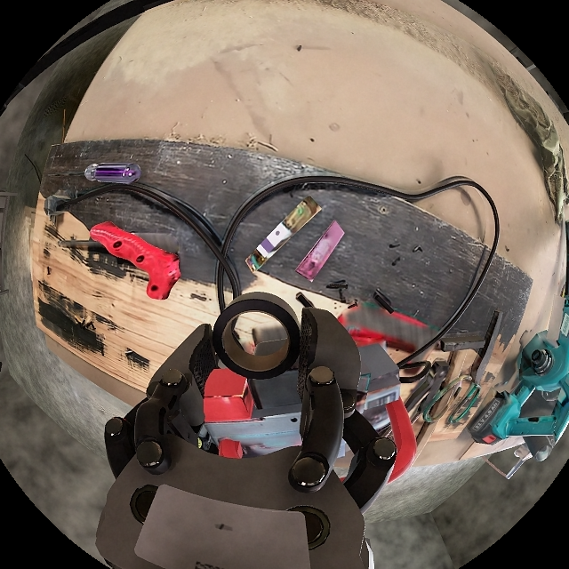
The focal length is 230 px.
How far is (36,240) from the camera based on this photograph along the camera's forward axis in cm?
23.2

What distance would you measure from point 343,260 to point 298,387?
15.7 cm

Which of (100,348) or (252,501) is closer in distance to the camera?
(252,501)

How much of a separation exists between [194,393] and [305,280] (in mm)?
182

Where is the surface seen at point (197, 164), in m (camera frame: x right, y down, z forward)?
(-0.097, -0.133, 0.220)

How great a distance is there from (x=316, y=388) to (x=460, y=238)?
0.291 metres

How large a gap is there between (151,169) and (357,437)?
308mm

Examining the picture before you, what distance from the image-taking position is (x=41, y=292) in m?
0.251

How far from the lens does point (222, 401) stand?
0.175 meters

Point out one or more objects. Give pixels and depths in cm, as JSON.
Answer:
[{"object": "wood handled hammer", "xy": [457, 359], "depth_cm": 25.2}, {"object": "black tape roll", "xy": [273, 369], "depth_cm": 12.1}, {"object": "pink rectangular block", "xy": [321, 245], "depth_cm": 22.7}, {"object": "black power cord", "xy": [54, 205], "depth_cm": 19.8}, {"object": "green handled scissors", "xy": [476, 370], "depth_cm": 25.8}]

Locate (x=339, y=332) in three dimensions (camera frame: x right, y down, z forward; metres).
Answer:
(0.020, 0.018, 0.082)

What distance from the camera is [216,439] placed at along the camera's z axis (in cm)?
18.6

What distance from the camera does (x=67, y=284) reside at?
9.75 inches

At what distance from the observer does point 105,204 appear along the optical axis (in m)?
0.226

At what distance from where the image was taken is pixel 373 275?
24.4 cm

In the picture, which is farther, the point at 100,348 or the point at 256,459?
the point at 100,348

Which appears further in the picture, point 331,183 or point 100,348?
point 100,348

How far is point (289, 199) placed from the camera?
0.750ft
